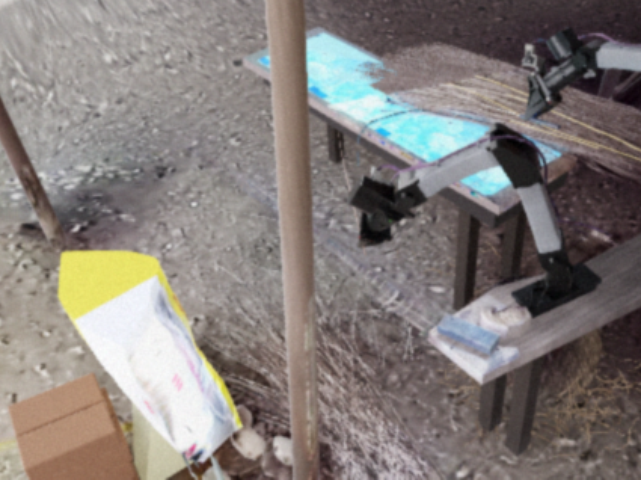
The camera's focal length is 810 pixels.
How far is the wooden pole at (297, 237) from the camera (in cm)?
164.5
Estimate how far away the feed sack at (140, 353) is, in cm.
194.7
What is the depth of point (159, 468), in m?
2.220
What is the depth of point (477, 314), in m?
1.906
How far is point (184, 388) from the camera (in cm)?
196.2
